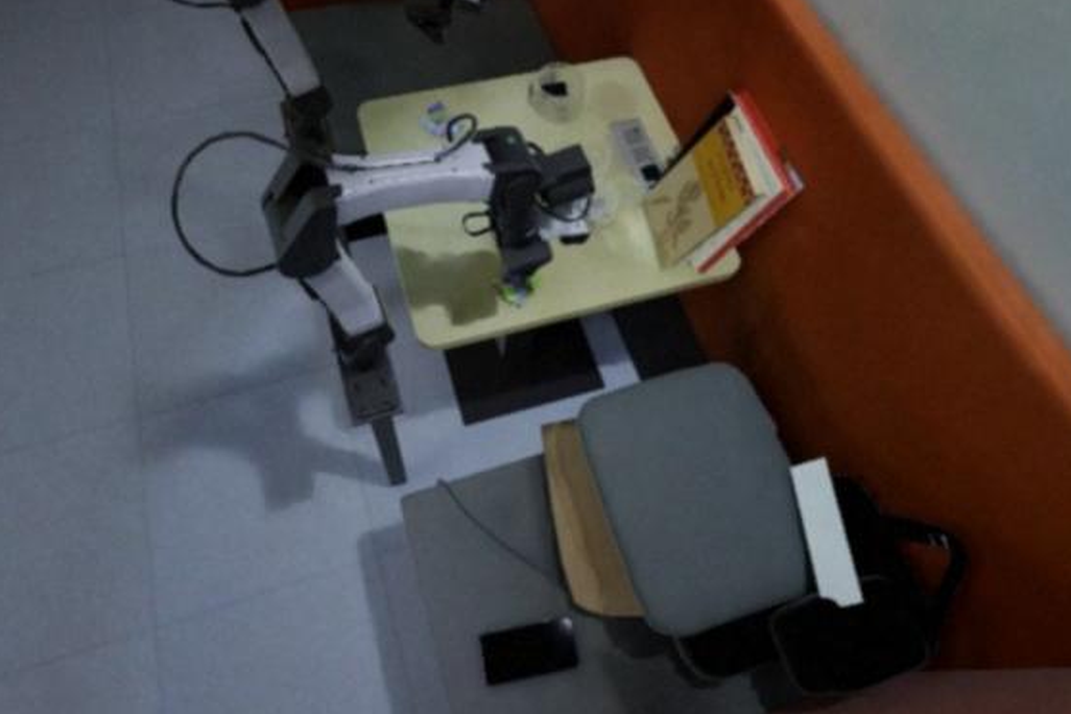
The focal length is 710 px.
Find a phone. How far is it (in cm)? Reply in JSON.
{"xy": [553, 645], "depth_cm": 120.2}
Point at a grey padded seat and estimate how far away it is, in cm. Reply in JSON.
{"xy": [691, 476], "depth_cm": 113.2}
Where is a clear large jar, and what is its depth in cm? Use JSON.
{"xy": [565, 106], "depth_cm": 136.6}
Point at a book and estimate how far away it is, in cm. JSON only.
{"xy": [720, 158], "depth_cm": 113.4}
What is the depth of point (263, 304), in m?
1.99
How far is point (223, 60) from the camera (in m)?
2.43
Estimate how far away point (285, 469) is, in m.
1.77
